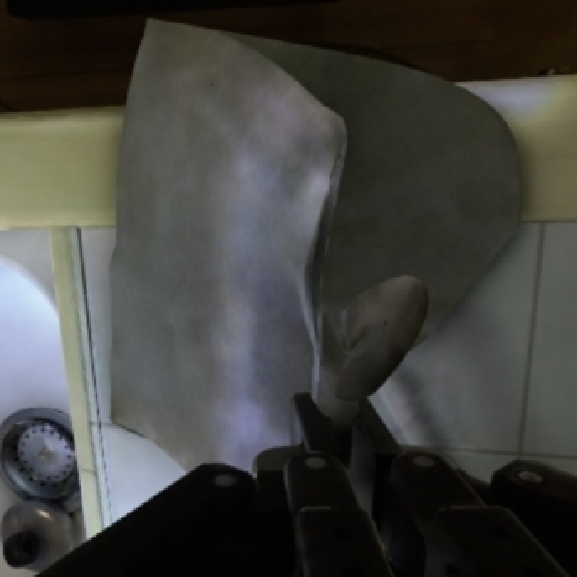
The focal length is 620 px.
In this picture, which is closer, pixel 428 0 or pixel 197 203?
pixel 197 203

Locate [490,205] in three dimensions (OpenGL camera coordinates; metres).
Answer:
(0.082, 0.033, -0.267)

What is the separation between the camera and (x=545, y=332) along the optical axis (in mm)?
287

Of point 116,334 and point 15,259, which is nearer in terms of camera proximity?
point 116,334

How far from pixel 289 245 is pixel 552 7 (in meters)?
1.107

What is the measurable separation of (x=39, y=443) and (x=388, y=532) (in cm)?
53.0

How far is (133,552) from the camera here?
9.0 centimetres

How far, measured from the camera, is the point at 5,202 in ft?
1.021

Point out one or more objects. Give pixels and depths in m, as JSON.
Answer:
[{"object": "sink drain strainer", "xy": [47, 473], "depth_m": 0.584}, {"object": "metal cap", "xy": [47, 529], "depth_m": 0.558}, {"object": "grey cloth", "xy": [329, 181], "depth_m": 0.145}]

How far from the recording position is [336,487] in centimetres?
11.2

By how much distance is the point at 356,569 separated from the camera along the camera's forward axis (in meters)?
0.083

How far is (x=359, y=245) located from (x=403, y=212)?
2.3 centimetres

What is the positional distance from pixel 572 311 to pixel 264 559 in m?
0.216

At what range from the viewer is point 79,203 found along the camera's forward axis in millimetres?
305

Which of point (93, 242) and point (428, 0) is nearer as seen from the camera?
point (93, 242)

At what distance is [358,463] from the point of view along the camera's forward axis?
0.144m

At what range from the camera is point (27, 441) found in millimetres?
580

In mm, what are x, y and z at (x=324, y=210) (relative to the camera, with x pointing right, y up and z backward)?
(8, 18, -151)
